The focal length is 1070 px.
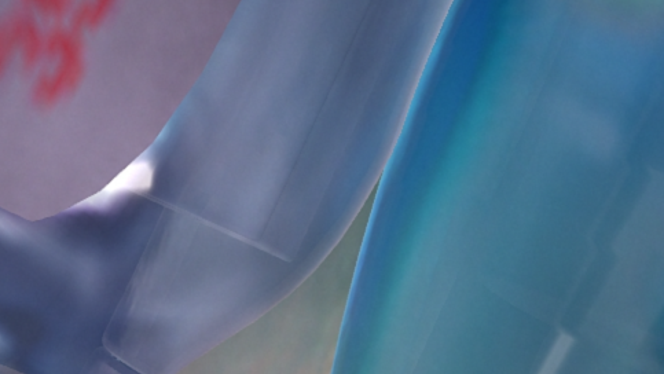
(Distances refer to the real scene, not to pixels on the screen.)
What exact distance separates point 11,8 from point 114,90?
0.039 ft

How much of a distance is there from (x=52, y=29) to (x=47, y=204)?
1.5 centimetres

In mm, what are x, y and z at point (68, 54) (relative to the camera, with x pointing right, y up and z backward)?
(-23, 12, -94)

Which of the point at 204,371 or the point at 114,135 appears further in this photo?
the point at 204,371

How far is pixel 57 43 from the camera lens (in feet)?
0.31

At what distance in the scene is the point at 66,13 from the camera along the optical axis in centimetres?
9.4

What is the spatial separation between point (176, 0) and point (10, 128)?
0.02m

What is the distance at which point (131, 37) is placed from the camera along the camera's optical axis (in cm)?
9.4

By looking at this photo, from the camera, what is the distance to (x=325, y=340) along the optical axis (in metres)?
0.19

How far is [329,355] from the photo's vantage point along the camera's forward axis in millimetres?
190

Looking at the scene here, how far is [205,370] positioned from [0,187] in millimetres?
100

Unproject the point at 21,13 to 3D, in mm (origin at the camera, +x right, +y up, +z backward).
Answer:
(-27, 15, -95)

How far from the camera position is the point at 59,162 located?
0.305 feet

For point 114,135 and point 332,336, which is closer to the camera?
point 114,135

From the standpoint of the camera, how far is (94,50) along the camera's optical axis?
0.308ft

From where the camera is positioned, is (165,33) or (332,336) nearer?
(165,33)

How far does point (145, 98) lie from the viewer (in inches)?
3.71

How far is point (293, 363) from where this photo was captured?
0.19 m

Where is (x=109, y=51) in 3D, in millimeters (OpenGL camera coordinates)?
(-19, 12, -94)
